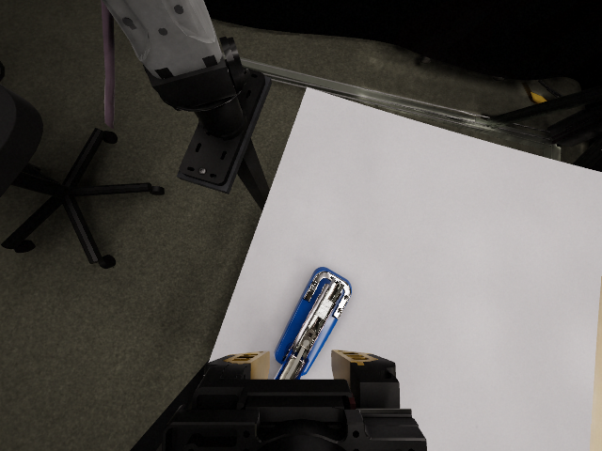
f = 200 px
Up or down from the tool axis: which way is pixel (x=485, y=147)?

Shift up.

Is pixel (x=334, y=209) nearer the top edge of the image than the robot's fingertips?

Yep.

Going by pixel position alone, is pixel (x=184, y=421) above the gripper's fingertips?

Nope.

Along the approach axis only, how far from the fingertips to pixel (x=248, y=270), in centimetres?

Pixel (x=248, y=270) is 11.3 centimetres ahead.

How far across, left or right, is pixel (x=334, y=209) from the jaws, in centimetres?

My estimate is 5.0 centimetres to the right.

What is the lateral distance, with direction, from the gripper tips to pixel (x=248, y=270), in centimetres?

About 7.4 centimetres to the left.

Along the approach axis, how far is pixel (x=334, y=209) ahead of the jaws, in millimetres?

124 millimetres in the pointing direction.

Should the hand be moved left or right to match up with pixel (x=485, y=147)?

Right, as far as I can tell.

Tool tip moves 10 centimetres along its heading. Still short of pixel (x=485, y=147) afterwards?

yep

